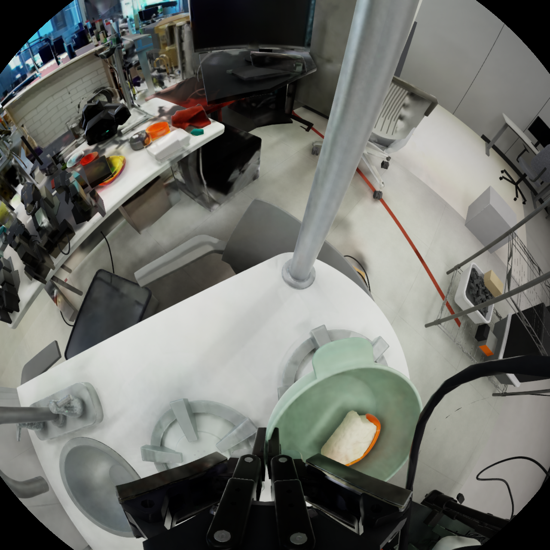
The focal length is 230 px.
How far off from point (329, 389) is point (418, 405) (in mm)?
74

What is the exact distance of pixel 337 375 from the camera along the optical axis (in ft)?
0.57

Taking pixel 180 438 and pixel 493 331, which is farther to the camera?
pixel 493 331

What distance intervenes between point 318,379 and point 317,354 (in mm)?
16

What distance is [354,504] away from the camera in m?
0.07

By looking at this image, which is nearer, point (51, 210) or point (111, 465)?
point (111, 465)

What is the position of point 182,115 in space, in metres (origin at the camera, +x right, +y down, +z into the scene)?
(-0.347, -0.598, 0.691)

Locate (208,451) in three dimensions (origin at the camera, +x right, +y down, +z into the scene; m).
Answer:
(-0.069, 0.185, 0.190)

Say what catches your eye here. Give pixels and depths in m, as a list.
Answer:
- salmon sushi toy (347,444): 0.142 m
- tap knob (73,408): 0.169 m

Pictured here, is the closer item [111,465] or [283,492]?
[283,492]

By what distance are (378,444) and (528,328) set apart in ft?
4.92

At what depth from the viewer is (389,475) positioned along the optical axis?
0.12m

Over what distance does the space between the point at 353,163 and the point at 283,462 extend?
0.557 feet

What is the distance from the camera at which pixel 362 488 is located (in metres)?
0.07

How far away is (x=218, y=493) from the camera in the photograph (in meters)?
0.08

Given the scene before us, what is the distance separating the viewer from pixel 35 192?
48.9 cm

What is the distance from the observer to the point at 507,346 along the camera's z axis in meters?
0.86

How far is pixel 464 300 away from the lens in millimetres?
1059
